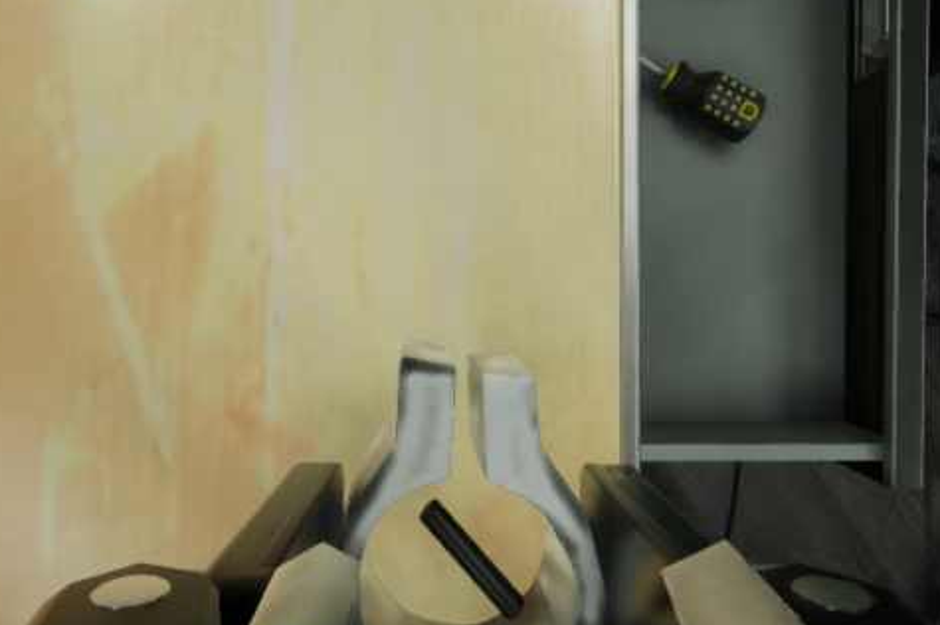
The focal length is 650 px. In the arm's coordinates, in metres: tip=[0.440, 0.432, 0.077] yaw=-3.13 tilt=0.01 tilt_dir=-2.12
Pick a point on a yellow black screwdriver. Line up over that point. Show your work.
Yellow black screwdriver: pixel (709, 105)
Spot straight below the gripper: (455, 440)
Offset right in the picture ≈ 0.156 m
Offset up in the picture ≈ 0.133 m
Picture right, in the arm's axes = (cos(yaw), sin(yaw)) = (cos(-3.13), sin(-3.13)) = (-1.000, -0.012)
Picture up, in the arm's axes = (-sin(yaw), cos(yaw)) = (0.012, -1.000)
Move = offset right × picture right + offset up × picture up = 0.156 × (-1.000, -0.012) + 0.133 × (0.012, -1.000) = (-0.154, -0.135) m
New position = tip + move = (0.440, 0.432) + (-0.154, -0.135) = (0.286, 0.297) m
Length of the move = √((-0.154)² + (-0.135)²) = 0.205 m
Lined up before moving (within 0.02 m)? 0.205 ≥ 0.02, so no
